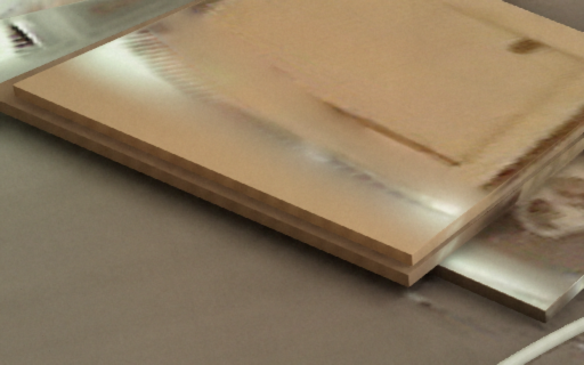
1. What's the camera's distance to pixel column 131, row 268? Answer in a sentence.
The estimated depth of pixel column 131, row 268 from the camera is 52 cm.
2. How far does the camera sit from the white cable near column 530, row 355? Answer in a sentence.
The scene depth at the white cable near column 530, row 355 is 49 cm.
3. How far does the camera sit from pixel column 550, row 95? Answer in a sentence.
In this image, the depth of pixel column 550, row 95 is roughly 54 cm.
